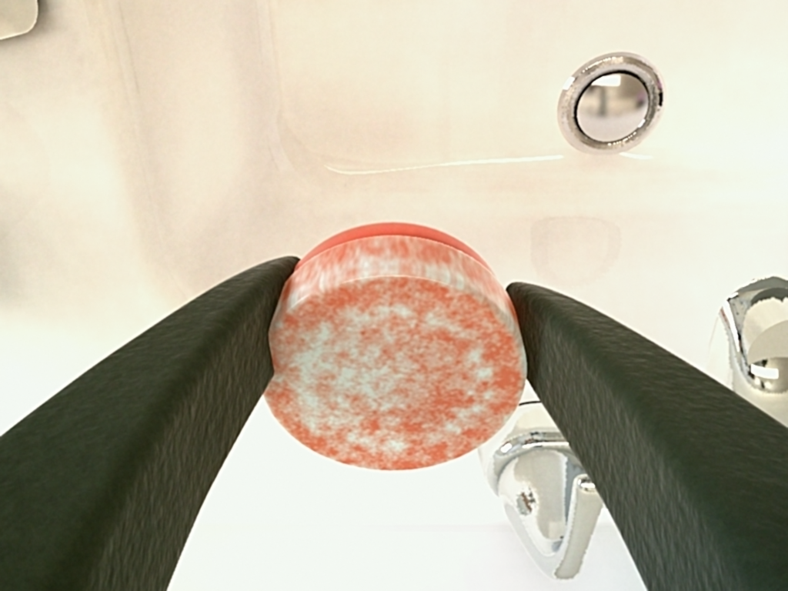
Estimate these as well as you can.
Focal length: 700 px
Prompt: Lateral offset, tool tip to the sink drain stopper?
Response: right 11.5cm

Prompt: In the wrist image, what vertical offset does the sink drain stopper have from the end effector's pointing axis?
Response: up 1.0cm

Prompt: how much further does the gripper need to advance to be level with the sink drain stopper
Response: roughly 24.4cm

